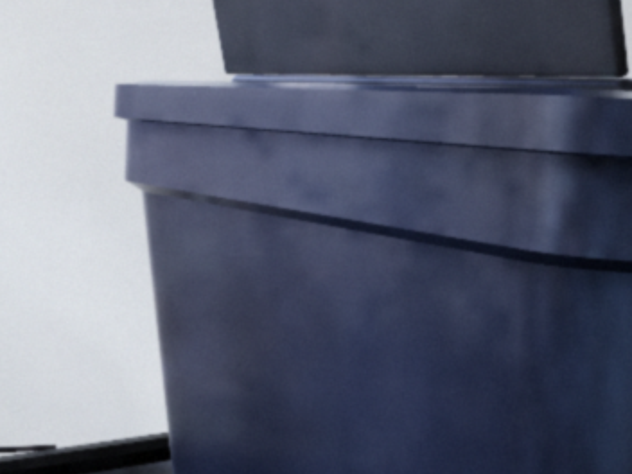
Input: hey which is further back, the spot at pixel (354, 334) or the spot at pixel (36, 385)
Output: The spot at pixel (36, 385)
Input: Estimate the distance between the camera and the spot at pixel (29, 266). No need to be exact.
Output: 141 centimetres
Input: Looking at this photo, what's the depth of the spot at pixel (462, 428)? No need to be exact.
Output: 52 centimetres
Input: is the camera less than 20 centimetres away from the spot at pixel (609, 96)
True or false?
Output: False
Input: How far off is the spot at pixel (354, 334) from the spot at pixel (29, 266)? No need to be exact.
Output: 87 centimetres
